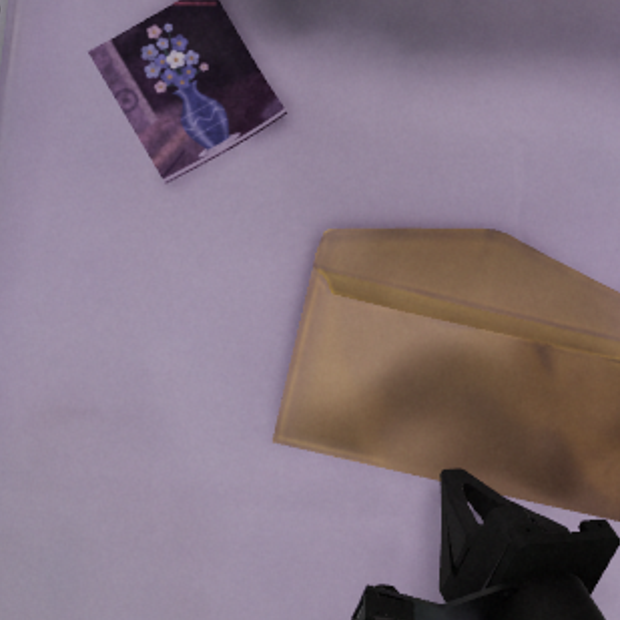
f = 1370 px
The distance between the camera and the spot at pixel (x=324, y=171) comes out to 85 cm.
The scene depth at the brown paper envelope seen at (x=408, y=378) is 82 cm.
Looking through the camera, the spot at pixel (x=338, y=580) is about 81 cm away.
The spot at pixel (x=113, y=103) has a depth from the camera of 85 cm.
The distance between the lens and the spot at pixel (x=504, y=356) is 82 cm.
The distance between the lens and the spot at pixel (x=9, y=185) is 84 cm.
